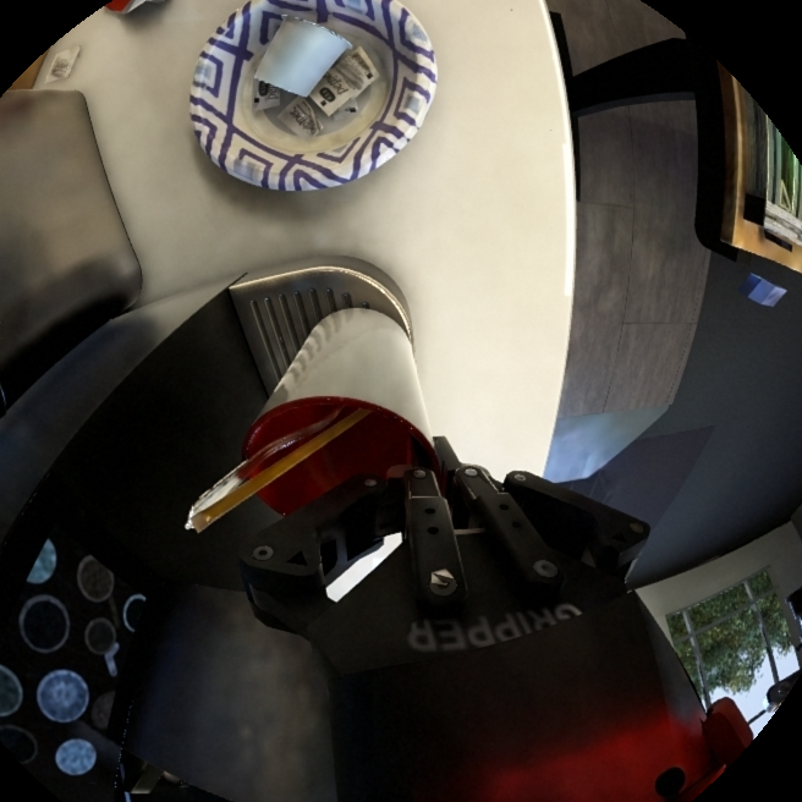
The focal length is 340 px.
Please say if the coffee pod at (295, 44) is on the left or right of the tool.
1: right 2: left
2: left
Please say if the pepper packet at (295, 117) is on the left or right of the tool.
1: left 2: right
1: left
Please say if the patterned paper bowl at (390, 51) is on the left or right of the tool.
1: right 2: left
2: left
Please say if the small pepper packet at (352, 65) is on the left or right of the tool.
1: right 2: left
2: left
